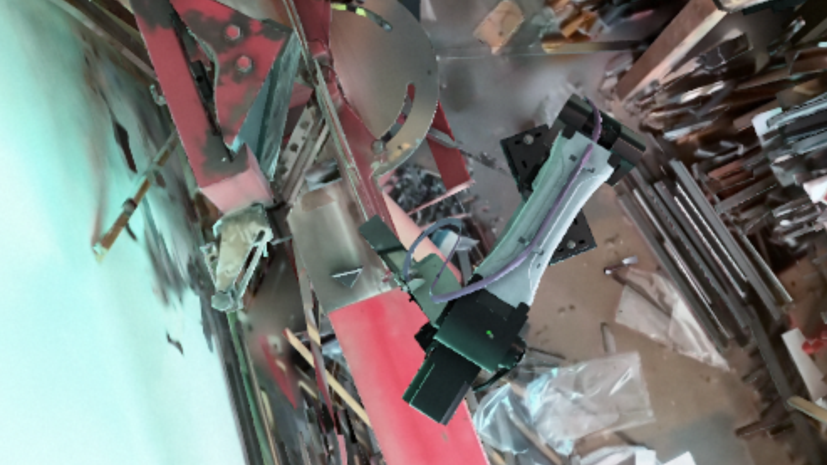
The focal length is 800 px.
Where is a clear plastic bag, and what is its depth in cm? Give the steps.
Position in the image: (569, 402)
Edges: (531, 412), (642, 388)
Span in pixels = √((642 − 531)² + (412 − 388)²) = 114 px
Real span ≈ 30.2 cm
Depth = focal length × real span ÷ span in pixels = 800 × 30.2 ÷ 114 = 211.9 cm
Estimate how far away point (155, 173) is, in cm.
154.5
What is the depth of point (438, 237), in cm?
204.2
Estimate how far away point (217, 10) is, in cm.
104.6
